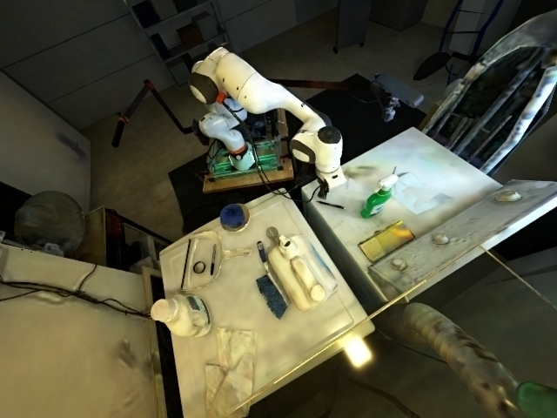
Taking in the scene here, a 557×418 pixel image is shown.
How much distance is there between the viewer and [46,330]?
1.693 ft

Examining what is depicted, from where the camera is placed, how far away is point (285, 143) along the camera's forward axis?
4.493ft

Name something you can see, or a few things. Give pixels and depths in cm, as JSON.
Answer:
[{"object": "small white detergent bottle", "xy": [185, 313], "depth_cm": 62.3}, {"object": "white paper sheet", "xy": [404, 179], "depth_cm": 95.8}, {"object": "white dustpan", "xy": [206, 241], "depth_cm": 90.7}, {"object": "flat rectangular container", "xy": [384, 245], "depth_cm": 82.4}, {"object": "blue hand brush", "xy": [263, 284], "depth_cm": 73.4}, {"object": "large white detergent jug", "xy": [292, 257], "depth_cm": 60.7}]

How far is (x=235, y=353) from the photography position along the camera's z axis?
0.667 m

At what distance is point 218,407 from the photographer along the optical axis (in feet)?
1.992

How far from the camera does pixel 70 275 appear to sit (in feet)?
2.087

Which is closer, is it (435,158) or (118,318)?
(118,318)

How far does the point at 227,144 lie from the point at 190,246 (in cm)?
57.5

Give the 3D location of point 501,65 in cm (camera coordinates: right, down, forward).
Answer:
(84.8, -54.4, 74.0)

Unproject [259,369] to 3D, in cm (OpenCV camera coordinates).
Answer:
(-6.2, 53.3, 64.7)

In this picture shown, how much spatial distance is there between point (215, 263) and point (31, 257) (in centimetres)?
53.4

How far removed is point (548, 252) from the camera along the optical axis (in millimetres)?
1191

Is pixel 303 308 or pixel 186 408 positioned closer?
pixel 303 308

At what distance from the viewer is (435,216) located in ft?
2.811

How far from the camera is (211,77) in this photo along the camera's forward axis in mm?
621

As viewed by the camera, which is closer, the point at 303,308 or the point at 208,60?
the point at 303,308

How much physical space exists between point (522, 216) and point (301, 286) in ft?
2.553

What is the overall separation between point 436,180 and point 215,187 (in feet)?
4.036
